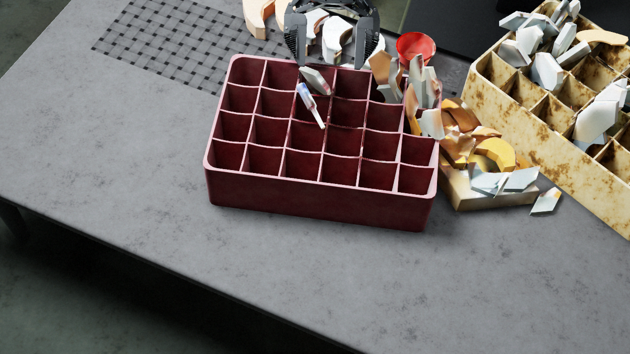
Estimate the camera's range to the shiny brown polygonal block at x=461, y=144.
138 centimeters.
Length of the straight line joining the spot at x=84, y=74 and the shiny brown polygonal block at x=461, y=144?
79 centimeters.
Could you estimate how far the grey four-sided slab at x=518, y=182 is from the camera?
134 centimeters.
